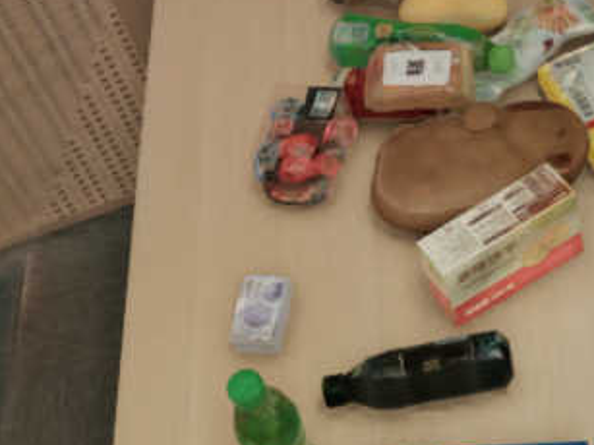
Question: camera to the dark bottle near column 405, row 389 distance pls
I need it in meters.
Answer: 1.19 metres

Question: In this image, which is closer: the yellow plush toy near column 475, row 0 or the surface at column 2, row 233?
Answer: The yellow plush toy near column 475, row 0

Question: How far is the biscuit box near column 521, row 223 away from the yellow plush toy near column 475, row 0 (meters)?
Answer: 0.35 metres

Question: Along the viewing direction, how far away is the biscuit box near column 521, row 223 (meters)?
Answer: 1.20 metres

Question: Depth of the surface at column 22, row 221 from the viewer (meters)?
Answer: 2.38 metres

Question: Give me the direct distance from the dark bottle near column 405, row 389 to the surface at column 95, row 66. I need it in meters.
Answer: 1.19 metres

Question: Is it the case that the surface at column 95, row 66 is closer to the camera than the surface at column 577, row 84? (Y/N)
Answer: N

